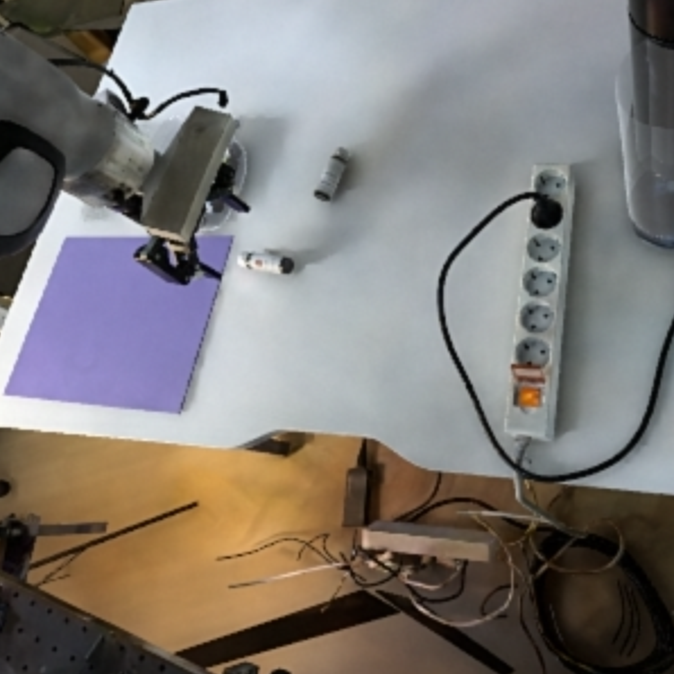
Tell me how far into the scene the clear water tank at (659, 184) sits, measured from the camera. 47.1 cm
Q: distance between the purple mat at (98, 292) and the clear water tank at (659, 184)? 82.8 cm
Please report the distance between the lens and the white power strip at (528, 340). 60.9 cm
Range to the purple mat at (98, 292)? 100.6 cm
At what distance from the camera does the surface at (274, 650) appear? 150.9 cm
Estimate, in the real 3D scene, the distance from the white power strip at (528, 340) to the surface at (467, 204). 21.9 cm
Give me the depth of the surface at (467, 204). 73.3 cm
Give the depth of the surface at (405, 163) relative to the camera. 80.0 cm
